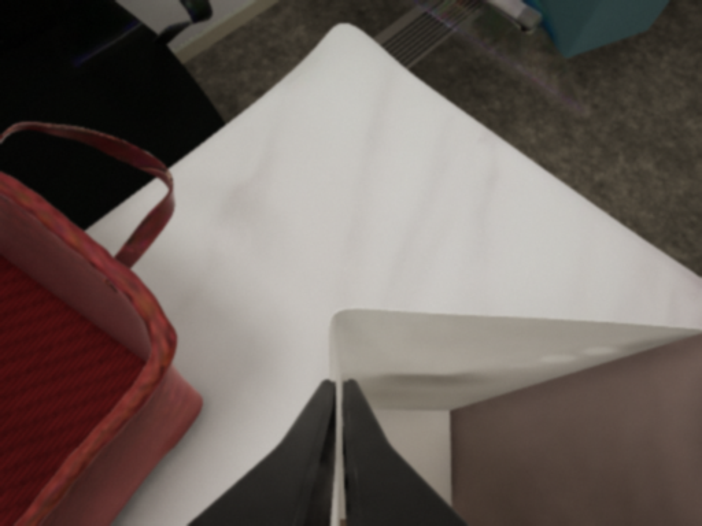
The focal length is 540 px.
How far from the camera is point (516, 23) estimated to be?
1652 mm

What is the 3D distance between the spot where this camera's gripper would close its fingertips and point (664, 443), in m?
0.09

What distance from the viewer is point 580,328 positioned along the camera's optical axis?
0.13 meters

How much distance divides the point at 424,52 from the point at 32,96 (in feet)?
3.47

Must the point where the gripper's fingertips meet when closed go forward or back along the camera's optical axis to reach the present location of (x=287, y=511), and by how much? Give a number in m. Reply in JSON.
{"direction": "back", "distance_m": 0.060}

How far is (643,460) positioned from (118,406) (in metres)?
0.24

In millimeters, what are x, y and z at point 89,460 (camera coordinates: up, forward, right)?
(-100, 272, -131)

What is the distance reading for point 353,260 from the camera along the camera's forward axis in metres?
0.51

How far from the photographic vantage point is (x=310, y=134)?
55.8cm

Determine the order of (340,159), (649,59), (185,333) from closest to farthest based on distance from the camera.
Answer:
(185,333) < (340,159) < (649,59)

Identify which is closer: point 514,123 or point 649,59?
point 514,123

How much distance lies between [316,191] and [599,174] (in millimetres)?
1177

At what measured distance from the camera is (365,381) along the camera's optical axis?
0.20m

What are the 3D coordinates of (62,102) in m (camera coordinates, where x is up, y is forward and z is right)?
(0.265, 0.890, -0.475)

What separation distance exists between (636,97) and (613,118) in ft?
0.39

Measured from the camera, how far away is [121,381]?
0.44 meters

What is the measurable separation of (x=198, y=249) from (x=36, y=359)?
158mm

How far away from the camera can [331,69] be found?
59.4cm

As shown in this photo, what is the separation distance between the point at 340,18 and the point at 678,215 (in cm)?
108.9

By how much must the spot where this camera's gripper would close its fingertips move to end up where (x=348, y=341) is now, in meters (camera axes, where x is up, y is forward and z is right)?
(0.007, 0.028, 0.002)

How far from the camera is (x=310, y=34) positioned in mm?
1562

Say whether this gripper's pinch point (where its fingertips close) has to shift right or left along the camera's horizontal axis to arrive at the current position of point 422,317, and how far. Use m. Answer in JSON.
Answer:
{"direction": "right", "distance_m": 0.020}

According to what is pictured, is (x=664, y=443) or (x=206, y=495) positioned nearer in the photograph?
(x=664, y=443)

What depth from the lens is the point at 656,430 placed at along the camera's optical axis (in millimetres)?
144

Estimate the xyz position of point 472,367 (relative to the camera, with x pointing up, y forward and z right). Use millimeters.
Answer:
(-35, 178, 40)

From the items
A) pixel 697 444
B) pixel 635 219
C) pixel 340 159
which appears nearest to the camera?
pixel 697 444

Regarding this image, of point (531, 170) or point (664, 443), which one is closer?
point (664, 443)
